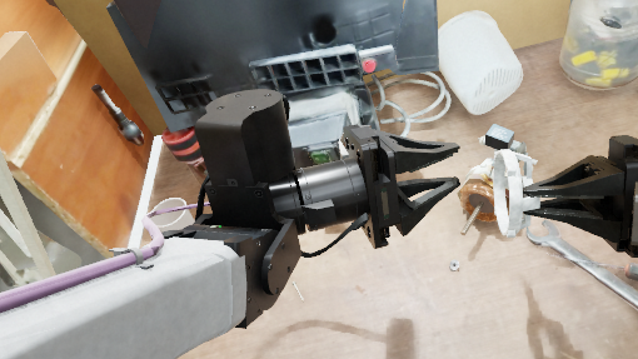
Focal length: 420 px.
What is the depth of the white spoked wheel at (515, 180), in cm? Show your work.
True size ≈ 7.6 cm
Edge pixels: (514, 152), (518, 231)
Size in pixels = √((518 - 514)² + (231 - 152)²) = 79 px
Depth = focal length · true size / size in pixels = 420 · 7.6 / 79 = 40.4 cm
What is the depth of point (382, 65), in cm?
60.3
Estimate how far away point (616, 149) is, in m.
0.38
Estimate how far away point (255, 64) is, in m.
0.59
